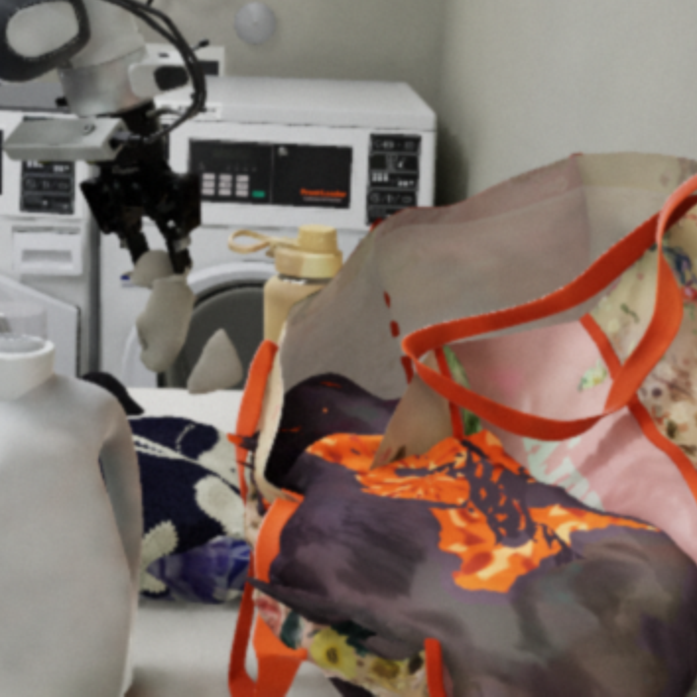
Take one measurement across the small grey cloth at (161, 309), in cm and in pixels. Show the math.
Real size ≈ 5.6 cm
Edge pixels: (138, 315), (192, 303)
Size in the image = √((192 - 138)² + (315 - 303)²) = 55 px
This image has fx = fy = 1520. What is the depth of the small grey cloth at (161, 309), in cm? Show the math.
Distance from the camera = focal length × real size / size in the image = 1520 × 5.6 / 55 = 154.8 cm
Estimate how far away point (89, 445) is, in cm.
104.5
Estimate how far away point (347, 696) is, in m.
1.074
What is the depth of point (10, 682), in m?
1.032
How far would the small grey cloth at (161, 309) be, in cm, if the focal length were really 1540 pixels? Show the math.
Distance from the camera = focal length × real size / size in the image = 1540 × 5.6 / 55 = 156.8 cm
